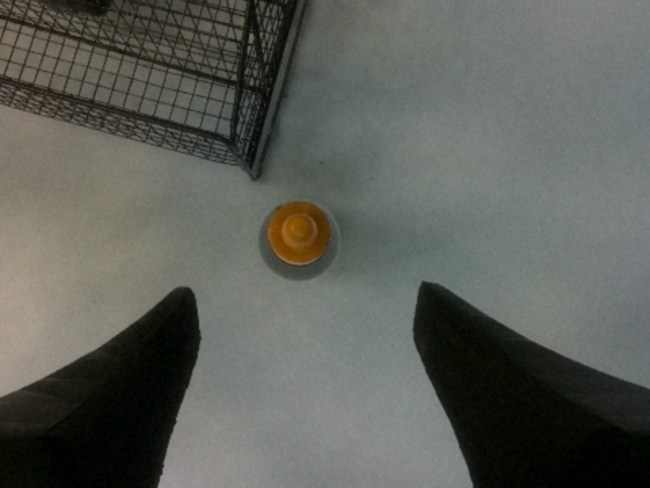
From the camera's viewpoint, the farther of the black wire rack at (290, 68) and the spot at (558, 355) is the black wire rack at (290, 68).
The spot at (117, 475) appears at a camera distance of 6 cm.
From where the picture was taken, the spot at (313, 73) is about 33 cm away.
